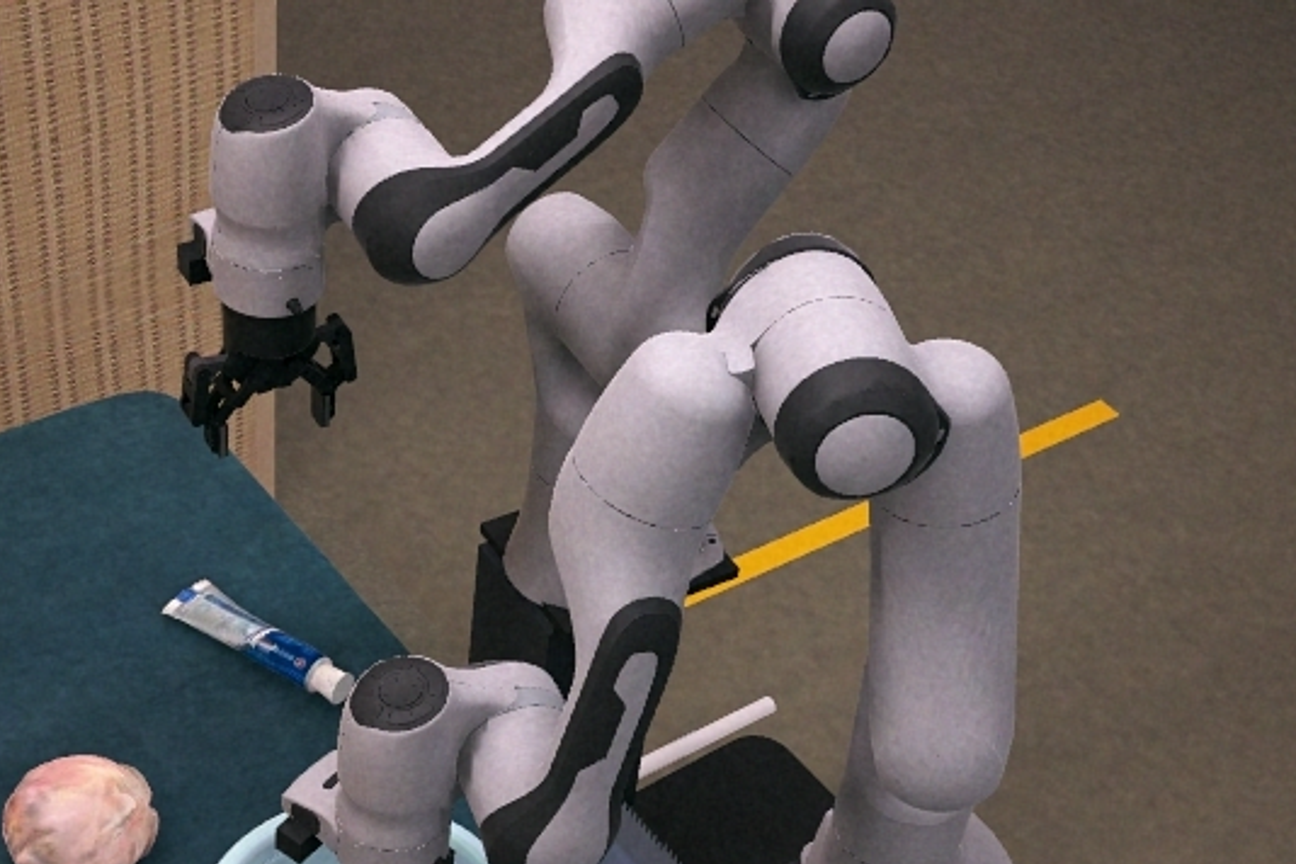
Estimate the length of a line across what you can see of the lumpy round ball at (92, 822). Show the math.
Physical size ≈ 12.3 cm
Edges: (4, 822), (157, 822)
Size in pixels = 157 - 4 = 153 px
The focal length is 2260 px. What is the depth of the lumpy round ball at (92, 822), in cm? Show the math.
Depth = focal length × physical size / size in pixels = 2260 × 12.3 / 153 = 181.7 cm
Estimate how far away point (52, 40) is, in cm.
258.0
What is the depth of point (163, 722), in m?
2.048
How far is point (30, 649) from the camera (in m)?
2.090
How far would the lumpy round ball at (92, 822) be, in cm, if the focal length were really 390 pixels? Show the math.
Depth = focal length × physical size / size in pixels = 390 × 12.3 / 153 = 31.4 cm
